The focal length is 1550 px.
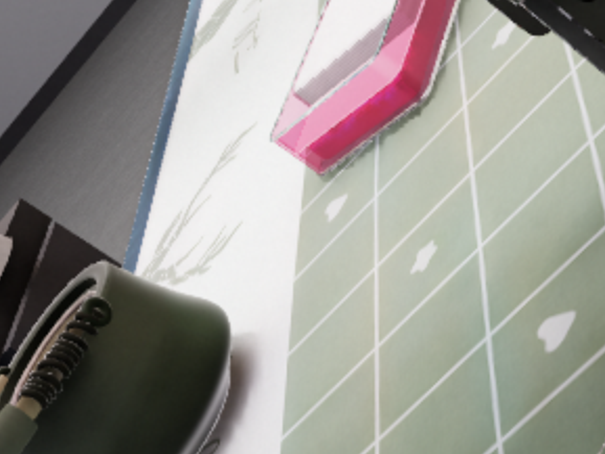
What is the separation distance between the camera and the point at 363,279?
0.553 meters

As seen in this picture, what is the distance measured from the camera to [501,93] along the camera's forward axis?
545mm

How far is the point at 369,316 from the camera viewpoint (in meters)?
0.528

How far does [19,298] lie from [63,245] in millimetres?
64

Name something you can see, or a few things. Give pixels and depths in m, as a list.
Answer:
- dark green kettle (147, 396): 0.562 m

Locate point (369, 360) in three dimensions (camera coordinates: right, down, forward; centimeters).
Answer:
(2.2, 4.4, 50.7)

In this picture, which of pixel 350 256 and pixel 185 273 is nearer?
pixel 350 256

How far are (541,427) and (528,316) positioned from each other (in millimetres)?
47

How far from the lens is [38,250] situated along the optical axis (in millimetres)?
1081

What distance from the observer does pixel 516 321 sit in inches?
17.23

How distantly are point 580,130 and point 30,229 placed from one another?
675 millimetres

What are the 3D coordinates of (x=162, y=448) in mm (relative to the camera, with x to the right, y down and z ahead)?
(-50, 79, 561)

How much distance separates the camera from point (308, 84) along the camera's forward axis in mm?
662

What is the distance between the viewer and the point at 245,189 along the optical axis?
29.27 inches

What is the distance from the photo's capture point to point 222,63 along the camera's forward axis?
94.4 cm

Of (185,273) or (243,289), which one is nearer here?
(243,289)

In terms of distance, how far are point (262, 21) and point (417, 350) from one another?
0.473m
